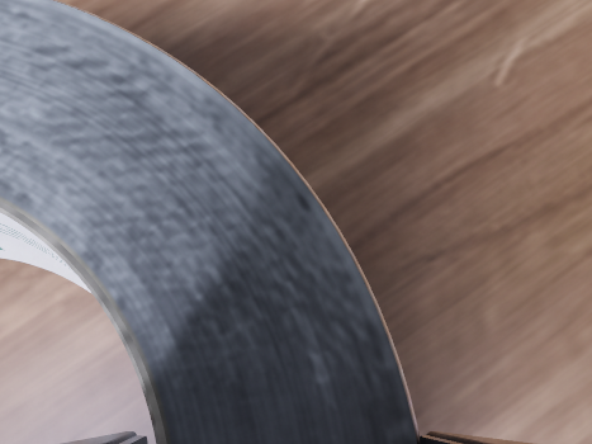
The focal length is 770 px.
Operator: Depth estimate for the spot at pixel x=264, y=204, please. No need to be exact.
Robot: 9 centimeters
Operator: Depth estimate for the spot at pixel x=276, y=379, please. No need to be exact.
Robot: 9 centimeters
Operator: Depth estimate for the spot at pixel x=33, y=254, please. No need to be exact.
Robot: 12 centimeters
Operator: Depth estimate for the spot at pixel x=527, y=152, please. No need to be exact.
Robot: 19 centimeters
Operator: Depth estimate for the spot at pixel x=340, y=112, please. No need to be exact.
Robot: 18 centimeters
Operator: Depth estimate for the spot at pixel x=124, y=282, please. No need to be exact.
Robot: 9 centimeters
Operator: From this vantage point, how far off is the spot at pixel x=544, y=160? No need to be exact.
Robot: 19 centimeters
